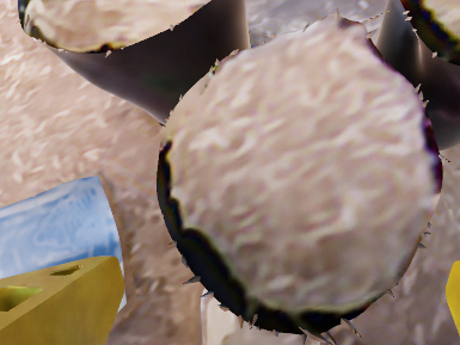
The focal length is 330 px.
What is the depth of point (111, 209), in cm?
21.4
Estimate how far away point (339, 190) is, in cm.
10.2
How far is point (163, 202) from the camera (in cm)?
11.2
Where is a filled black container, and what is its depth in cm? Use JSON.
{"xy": [282, 184], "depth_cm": 10.4}
